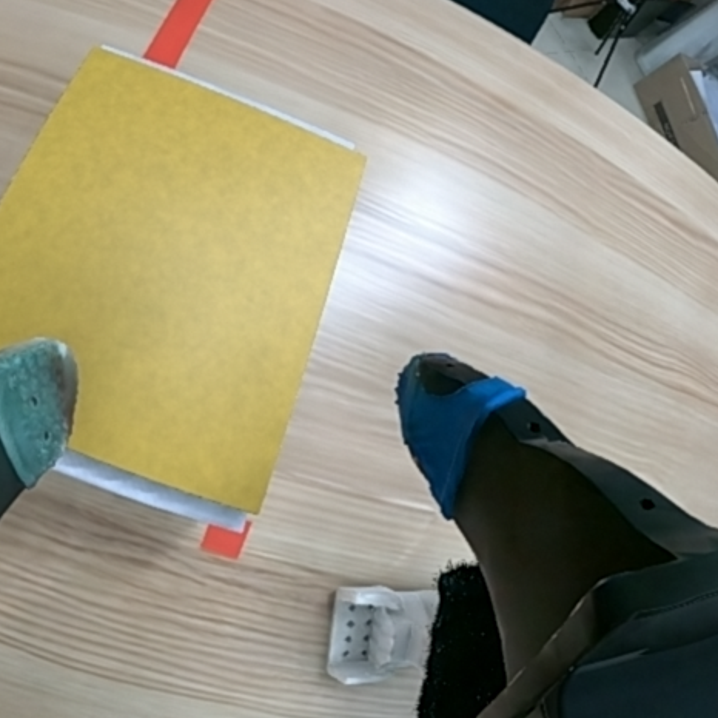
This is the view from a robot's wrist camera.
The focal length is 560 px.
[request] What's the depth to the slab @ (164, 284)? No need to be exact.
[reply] approximately 17 cm
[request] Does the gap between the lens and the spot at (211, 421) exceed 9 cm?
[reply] yes
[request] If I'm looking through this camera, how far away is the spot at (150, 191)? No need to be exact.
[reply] approximately 17 cm
